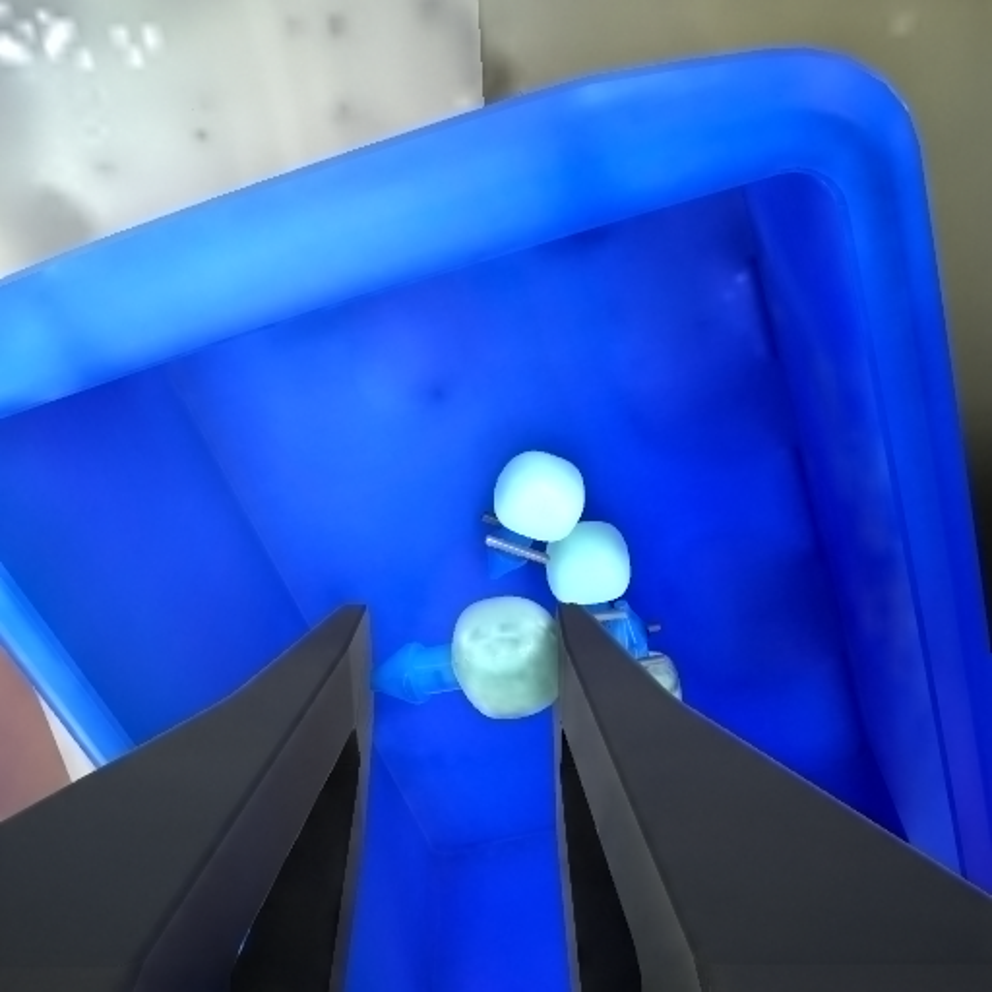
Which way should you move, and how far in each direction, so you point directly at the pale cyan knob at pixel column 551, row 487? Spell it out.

Right one centimetre; up zero centimetres

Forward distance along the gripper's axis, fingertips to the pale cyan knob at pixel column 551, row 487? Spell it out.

Four centimetres

